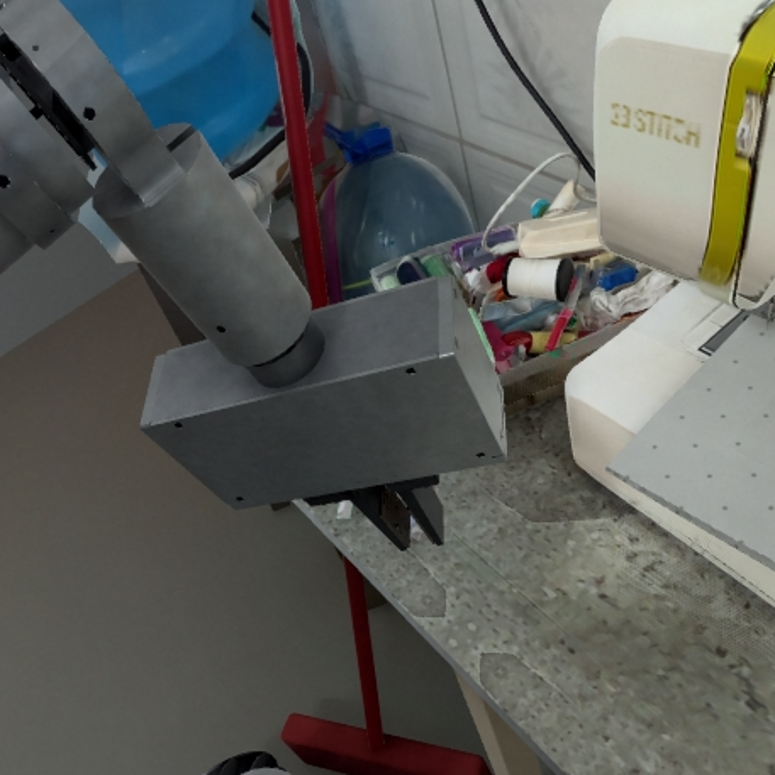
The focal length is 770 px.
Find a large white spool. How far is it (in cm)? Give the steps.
Position in the image: (536, 278)
Edges: (502, 277), (571, 280)
Apparent size = √((571 − 502)² + (280 − 277)²) = 69 px
Real size ≈ 4.7 cm
Distance = focal length × real size / apparent size = 770 × 4.7 / 69 = 52.4 cm
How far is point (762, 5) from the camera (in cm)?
26.0
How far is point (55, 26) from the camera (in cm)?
20.5
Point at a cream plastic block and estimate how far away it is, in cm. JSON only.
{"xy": [553, 231], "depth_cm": 53.9}
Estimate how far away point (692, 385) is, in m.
0.415
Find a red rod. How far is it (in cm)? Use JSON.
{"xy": [363, 750], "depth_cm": 109.1}
